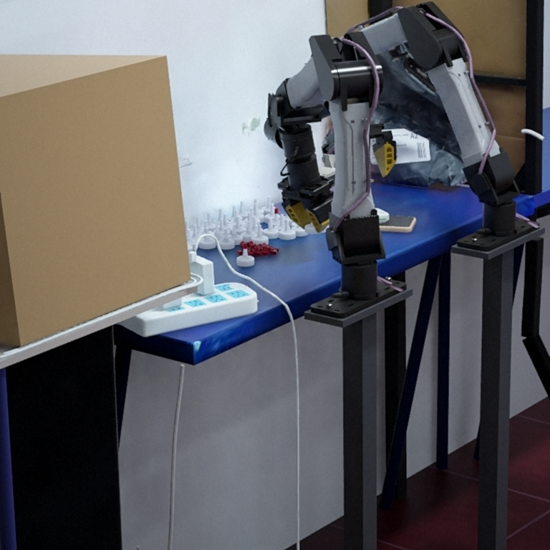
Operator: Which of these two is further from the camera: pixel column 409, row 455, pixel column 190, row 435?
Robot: Pixel column 409, row 455
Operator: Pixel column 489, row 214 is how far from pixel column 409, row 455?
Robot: Approximately 104 cm
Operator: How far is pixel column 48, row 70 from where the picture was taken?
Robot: Approximately 291 cm
